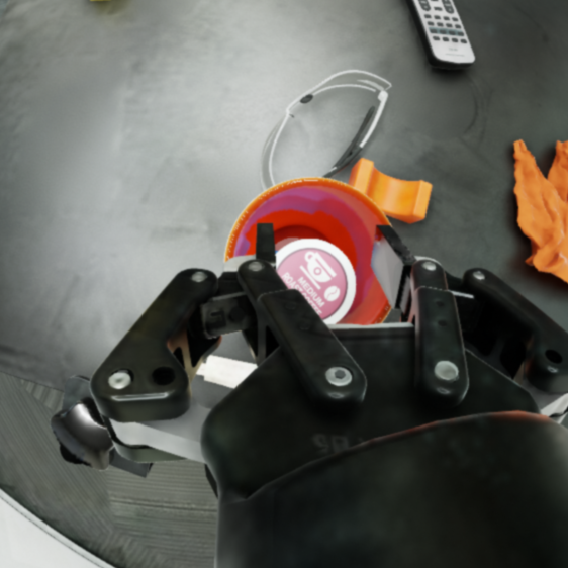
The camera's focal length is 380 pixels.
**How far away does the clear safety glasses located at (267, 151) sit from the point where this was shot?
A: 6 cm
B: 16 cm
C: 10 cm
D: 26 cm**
D: 26 cm

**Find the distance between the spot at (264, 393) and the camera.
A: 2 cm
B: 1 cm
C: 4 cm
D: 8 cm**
D: 8 cm

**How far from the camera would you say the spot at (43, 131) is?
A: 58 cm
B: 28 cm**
B: 28 cm

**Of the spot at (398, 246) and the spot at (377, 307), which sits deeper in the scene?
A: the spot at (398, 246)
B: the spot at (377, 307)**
B: the spot at (377, 307)

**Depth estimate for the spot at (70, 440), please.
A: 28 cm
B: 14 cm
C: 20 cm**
C: 20 cm

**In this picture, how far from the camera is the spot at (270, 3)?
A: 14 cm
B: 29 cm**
B: 29 cm

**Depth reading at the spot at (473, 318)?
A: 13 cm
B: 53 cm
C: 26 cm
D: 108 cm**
A: 13 cm

